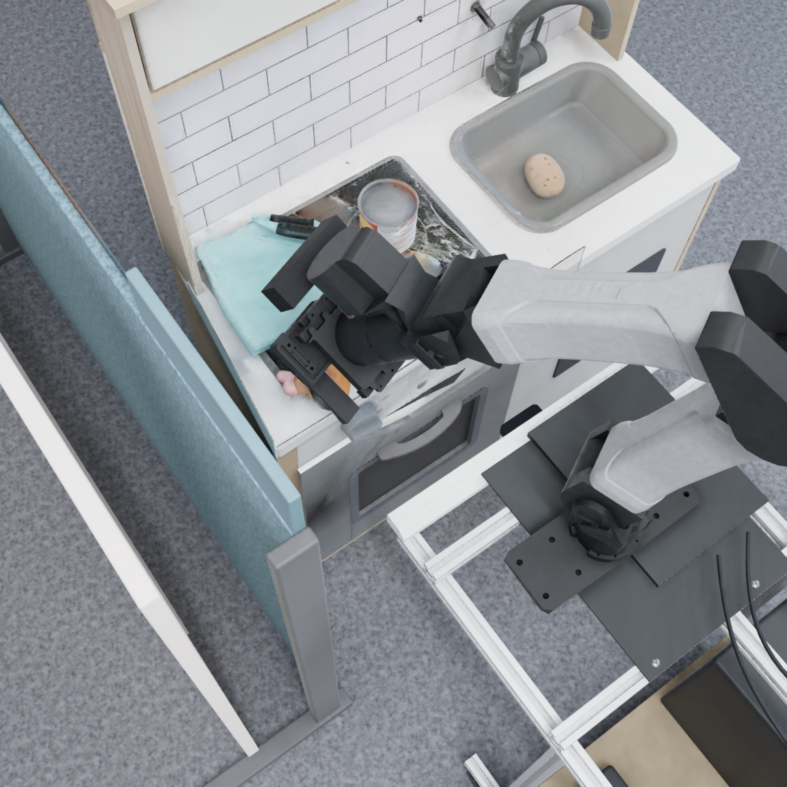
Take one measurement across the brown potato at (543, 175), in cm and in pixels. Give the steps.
True size ≈ 4.1 cm
Edges: (528, 183), (560, 167)
Size in the image = sqrt((560 - 528)^2 + (183 - 167)^2) = 36 px
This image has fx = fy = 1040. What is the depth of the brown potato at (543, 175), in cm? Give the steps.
Distance from the camera = focal length * true size / size in the image = 1040 * 4.1 / 36 = 118.4 cm
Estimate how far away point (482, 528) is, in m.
1.030
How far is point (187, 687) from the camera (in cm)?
156.3
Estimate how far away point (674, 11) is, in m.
2.228
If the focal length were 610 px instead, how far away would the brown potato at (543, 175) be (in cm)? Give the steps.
Distance from the camera = focal length * true size / size in the image = 610 * 4.1 / 36 = 69.5 cm
